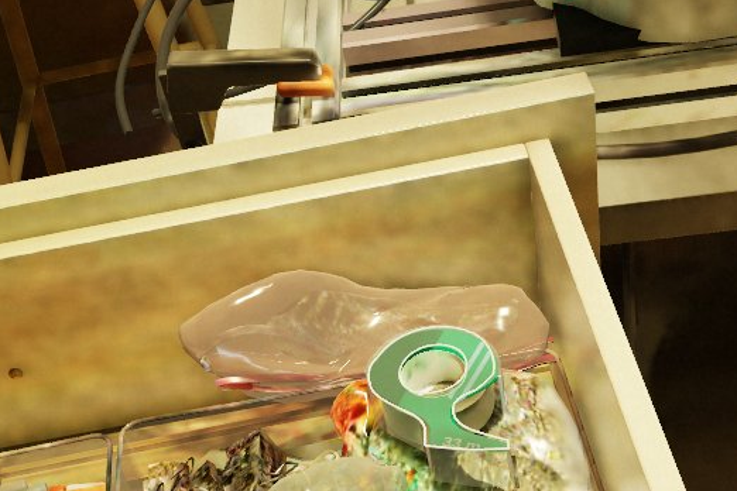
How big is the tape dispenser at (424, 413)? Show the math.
Actual size ~ 6.2 cm
Edge pixels: (377, 421), (506, 401)
Size in the image = sqrt((506 - 377)**2 + (421 - 401)**2) = 131 px
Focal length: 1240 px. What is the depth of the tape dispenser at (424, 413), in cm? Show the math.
Distance = focal length * actual size / size in the image = 1240 * 6.2 / 131 = 58.7 cm
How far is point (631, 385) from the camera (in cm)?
48.9
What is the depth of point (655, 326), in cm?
80.5
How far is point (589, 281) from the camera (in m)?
0.537
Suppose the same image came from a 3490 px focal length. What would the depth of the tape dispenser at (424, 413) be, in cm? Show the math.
Distance = focal length * actual size / size in the image = 3490 * 6.2 / 131 = 165.2 cm
